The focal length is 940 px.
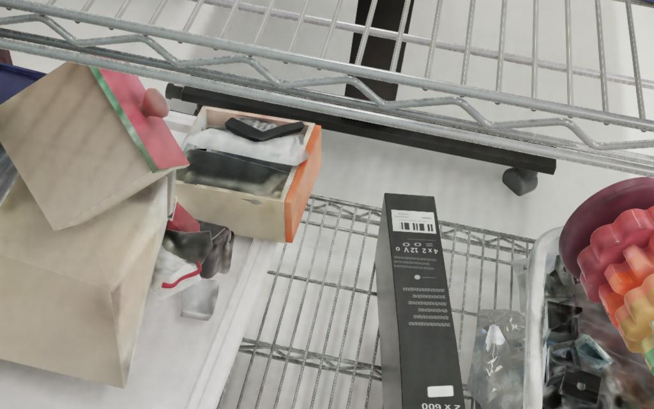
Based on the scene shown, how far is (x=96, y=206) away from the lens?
74.5cm

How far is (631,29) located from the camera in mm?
590

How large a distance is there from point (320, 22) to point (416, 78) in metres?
0.08

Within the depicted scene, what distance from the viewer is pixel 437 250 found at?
1.10 metres

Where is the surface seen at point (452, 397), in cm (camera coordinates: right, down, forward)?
(12.6, 19.3, 94.8)

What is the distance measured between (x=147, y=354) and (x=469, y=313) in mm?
466

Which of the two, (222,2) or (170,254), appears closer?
(222,2)

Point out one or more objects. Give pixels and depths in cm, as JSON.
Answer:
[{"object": "black handle", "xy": [296, 128], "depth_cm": 102.5}, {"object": "long black box", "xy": [423, 295], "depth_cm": 104.4}]

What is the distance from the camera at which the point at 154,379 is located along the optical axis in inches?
34.30

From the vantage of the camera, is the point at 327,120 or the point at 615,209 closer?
the point at 615,209

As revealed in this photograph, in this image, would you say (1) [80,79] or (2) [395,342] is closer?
(1) [80,79]

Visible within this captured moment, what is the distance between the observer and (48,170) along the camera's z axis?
740mm

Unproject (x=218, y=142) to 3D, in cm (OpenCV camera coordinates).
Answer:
(-11.6, -6.5, 100.4)

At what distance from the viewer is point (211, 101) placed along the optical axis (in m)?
1.54

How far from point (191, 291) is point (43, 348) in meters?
0.16

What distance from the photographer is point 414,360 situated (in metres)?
0.98

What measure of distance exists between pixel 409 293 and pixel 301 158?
19.5cm

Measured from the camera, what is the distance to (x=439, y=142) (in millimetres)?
1518
